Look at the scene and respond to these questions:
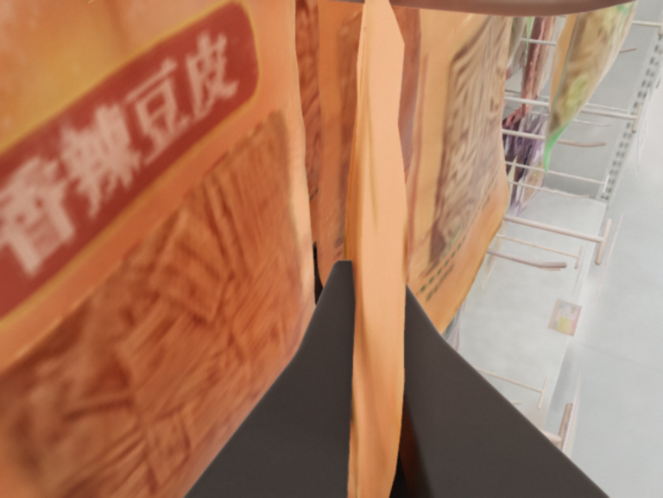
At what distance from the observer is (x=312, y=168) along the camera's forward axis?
1.244ft

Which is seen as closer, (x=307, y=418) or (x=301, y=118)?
(x=307, y=418)

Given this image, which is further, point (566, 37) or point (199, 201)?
point (566, 37)

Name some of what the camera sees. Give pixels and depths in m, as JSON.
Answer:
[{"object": "price tag", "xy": [561, 322], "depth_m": 1.153}]

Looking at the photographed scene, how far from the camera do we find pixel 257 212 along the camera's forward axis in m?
0.208

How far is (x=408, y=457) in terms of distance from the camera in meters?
0.067

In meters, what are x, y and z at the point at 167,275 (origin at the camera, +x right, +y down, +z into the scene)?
(-0.045, 0.007, 0.167)

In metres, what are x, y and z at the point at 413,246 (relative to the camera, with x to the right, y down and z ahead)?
(0.039, -0.001, 0.295)

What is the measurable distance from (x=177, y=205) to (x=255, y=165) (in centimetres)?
4.2

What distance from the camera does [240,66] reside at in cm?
17.8

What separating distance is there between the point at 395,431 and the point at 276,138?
161 millimetres

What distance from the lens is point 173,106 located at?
158 mm

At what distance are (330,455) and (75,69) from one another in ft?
0.326

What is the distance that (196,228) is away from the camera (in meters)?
0.175

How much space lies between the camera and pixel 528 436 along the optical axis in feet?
0.205

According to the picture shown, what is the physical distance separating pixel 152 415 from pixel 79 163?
8.1cm

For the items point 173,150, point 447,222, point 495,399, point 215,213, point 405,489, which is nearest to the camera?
point 495,399

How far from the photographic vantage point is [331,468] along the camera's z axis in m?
0.062
